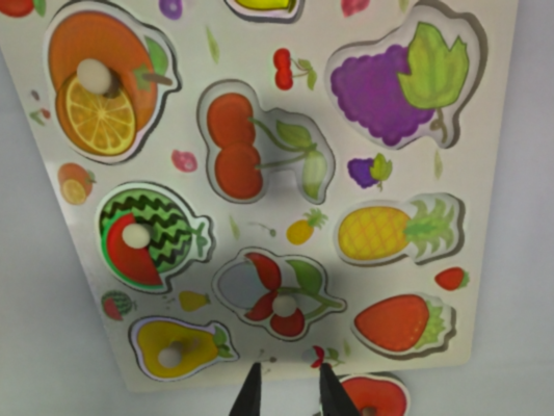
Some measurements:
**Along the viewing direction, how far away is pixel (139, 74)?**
89 mm.

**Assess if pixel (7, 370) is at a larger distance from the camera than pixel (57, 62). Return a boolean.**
True

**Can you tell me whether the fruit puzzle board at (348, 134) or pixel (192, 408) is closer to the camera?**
The fruit puzzle board at (348, 134).

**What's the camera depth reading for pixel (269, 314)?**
116 mm.

